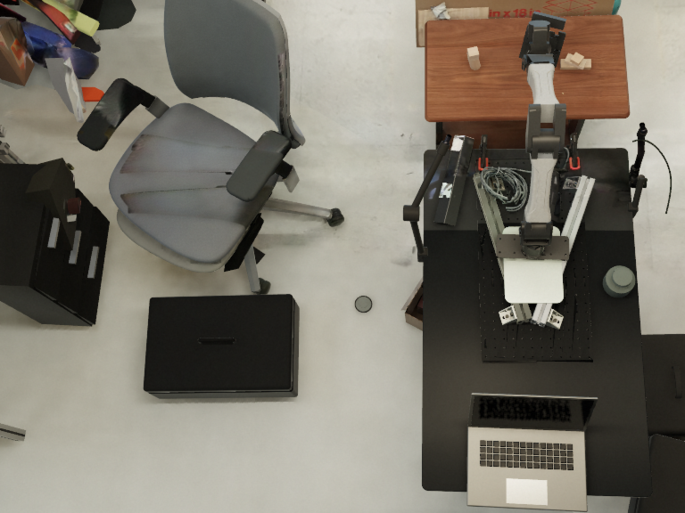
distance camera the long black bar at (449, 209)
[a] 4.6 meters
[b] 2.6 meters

b

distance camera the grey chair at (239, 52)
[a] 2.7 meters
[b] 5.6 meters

a

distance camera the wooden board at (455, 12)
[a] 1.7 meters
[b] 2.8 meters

b

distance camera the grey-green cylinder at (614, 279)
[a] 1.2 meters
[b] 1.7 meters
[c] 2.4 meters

c

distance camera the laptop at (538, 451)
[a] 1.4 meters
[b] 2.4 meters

b

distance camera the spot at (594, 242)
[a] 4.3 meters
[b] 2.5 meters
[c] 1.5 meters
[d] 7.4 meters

b

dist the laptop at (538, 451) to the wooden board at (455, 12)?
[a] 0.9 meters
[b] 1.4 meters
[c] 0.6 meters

b

